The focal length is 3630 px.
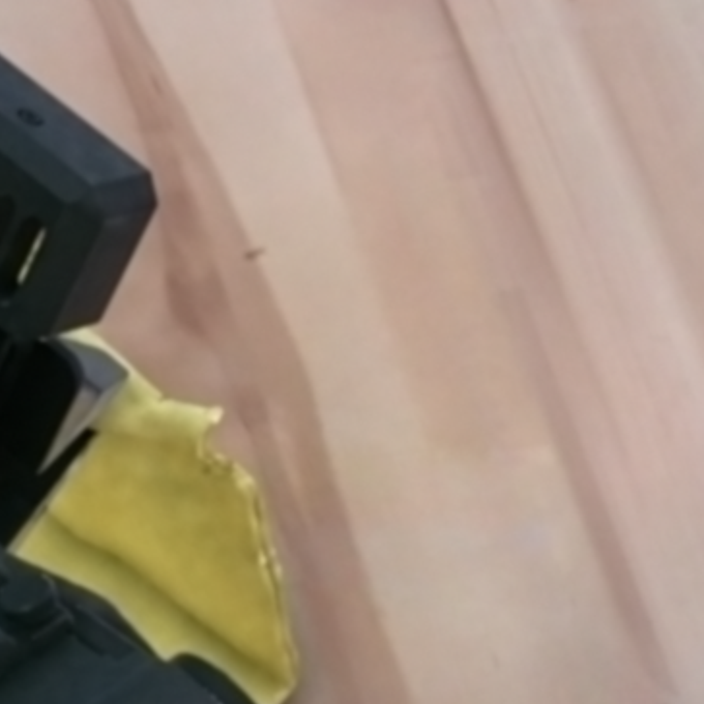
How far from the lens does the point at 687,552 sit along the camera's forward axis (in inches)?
41.25

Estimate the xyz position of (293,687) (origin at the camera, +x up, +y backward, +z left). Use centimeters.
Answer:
(-9.3, -100.7, 1.6)

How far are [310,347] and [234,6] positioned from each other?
0.134 meters

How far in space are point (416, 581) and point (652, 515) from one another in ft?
0.239

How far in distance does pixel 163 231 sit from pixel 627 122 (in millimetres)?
152

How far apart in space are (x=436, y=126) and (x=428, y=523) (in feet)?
0.481

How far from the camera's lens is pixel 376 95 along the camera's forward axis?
3.737 feet

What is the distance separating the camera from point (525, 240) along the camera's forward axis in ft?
3.639

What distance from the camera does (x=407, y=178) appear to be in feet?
3.677

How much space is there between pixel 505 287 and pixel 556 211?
0.110 feet

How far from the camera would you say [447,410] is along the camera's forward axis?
107.2cm

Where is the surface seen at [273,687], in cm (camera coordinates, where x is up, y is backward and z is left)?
(-9.3, -100.5, 2.2)

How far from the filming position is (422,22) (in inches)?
45.56

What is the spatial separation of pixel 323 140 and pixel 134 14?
0.078 meters

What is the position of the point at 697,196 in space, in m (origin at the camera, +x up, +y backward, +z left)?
(0.048, -1.122, -0.107)

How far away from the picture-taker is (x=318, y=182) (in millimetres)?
1118

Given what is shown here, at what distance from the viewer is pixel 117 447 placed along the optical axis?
3.144ft

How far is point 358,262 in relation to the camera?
110.1 centimetres
